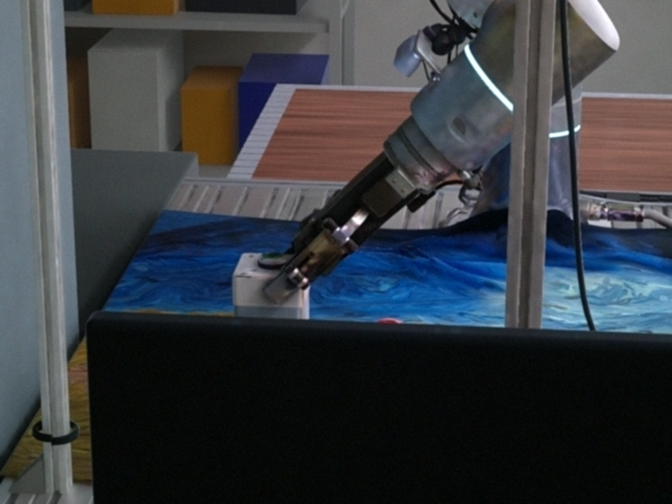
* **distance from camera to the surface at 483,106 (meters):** 1.75
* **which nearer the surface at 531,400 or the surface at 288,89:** surface at 531,400
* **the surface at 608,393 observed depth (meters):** 1.15
